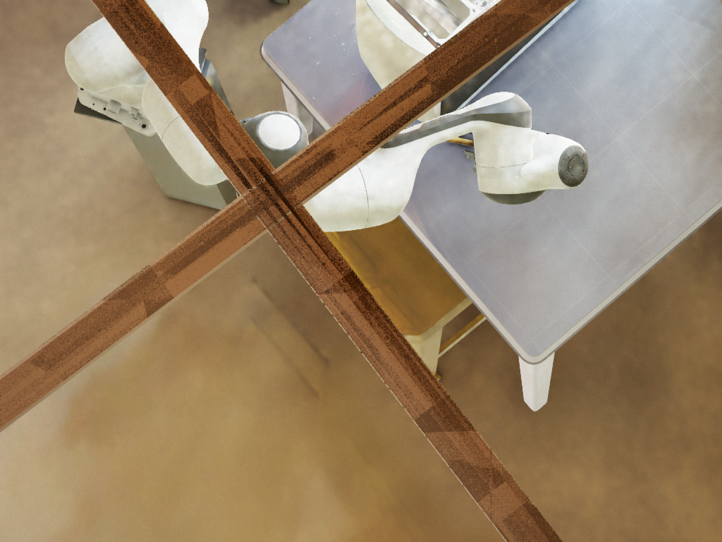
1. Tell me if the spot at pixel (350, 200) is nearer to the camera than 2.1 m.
no
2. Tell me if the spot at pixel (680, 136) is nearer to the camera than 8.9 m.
yes
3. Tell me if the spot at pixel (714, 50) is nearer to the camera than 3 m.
no
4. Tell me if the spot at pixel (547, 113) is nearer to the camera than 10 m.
yes
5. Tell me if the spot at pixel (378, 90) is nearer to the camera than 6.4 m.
yes
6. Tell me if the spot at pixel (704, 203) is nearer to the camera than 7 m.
yes
